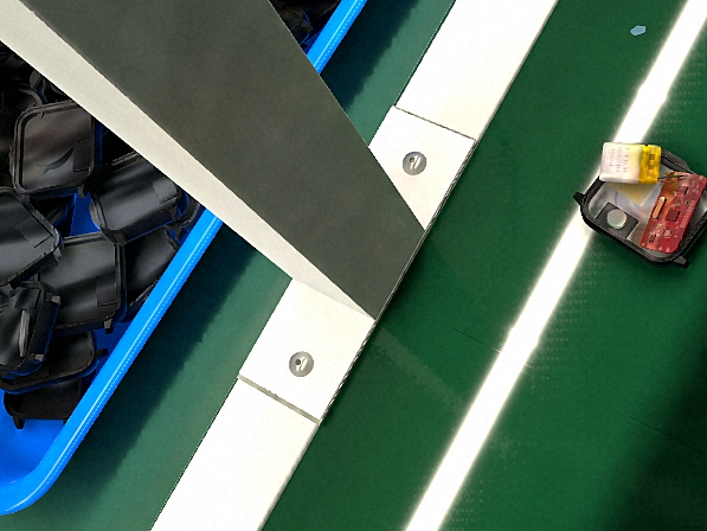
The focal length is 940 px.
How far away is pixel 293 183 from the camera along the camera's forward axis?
266 mm

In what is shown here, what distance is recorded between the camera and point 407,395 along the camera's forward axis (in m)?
0.354

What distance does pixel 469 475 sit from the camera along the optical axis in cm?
33.8

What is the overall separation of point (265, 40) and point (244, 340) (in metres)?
0.175

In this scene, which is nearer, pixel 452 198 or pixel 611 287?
pixel 611 287

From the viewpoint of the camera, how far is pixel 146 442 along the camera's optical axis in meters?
0.379

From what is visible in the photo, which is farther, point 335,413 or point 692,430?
point 335,413

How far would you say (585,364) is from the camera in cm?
33.7

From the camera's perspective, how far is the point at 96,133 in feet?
1.303

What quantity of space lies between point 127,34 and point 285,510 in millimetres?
217

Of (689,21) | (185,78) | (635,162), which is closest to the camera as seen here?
(185,78)

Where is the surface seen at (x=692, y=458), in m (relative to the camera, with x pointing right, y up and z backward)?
(0.116, -0.066, -0.317)

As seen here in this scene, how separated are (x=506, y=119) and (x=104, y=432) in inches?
8.11

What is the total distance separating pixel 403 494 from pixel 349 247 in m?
0.096

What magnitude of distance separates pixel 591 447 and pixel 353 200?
122 millimetres

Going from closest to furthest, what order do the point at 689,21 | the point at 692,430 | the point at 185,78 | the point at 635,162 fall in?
the point at 185,78, the point at 692,430, the point at 635,162, the point at 689,21

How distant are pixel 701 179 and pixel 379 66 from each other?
0.142 m

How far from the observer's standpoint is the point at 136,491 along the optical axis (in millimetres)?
373

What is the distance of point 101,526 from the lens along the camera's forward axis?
14.70 inches

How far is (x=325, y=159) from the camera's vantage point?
27.6 centimetres

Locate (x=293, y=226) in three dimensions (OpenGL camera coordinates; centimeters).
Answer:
(-1.8, 1.1, -27.6)

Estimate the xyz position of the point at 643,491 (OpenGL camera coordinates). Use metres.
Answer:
(0.099, -0.077, -0.318)
